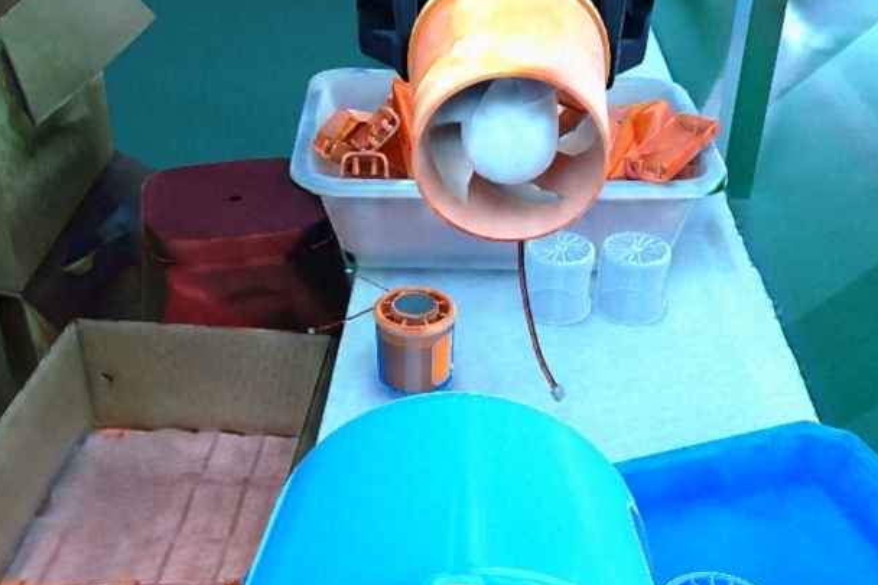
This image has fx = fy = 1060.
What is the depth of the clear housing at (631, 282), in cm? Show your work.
Actual size ≈ 7.7 cm
Opposite edges: (626, 324), (638, 232)
Apparent size = √((638 - 626)² + (324 - 232)²) = 93 px
Depth = focal length × actual size / apparent size = 1060 × 7.7 / 93 = 87.8 cm
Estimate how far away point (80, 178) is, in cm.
172.3
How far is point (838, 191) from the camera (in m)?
1.069
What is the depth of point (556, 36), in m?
0.265
